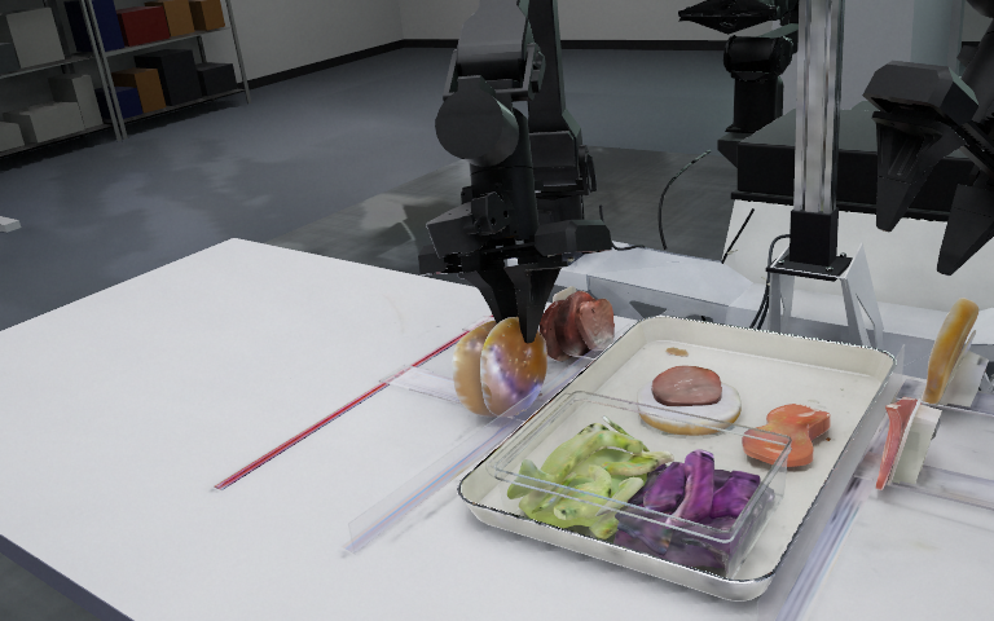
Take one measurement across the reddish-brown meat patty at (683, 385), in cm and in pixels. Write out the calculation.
Physical span ≈ 6.3 cm
Opposite edges: (651, 385), (721, 385)
Span in pixels = 721 - 651 = 70 px
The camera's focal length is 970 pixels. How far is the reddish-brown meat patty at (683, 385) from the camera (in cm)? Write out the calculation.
Distance = focal length × physical span / span in pixels = 970 × 6.3 / 70 = 87.3 cm
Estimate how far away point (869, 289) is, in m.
1.08
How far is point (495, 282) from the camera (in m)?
0.88
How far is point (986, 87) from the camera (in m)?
0.65
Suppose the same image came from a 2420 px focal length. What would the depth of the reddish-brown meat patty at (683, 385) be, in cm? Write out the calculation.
Distance = focal length × physical span / span in pixels = 2420 × 6.3 / 70 = 217.8 cm
